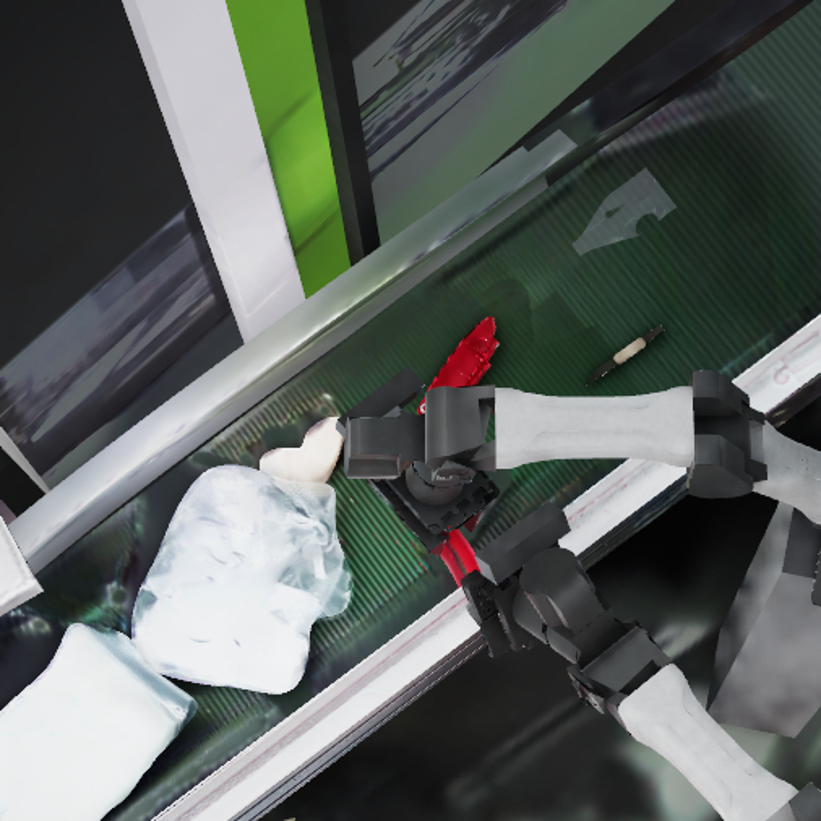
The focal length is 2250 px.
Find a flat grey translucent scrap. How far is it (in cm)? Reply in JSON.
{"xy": [640, 202], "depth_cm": 244.0}
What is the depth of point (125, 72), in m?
1.870
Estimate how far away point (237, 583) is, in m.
2.363
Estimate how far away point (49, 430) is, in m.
2.335
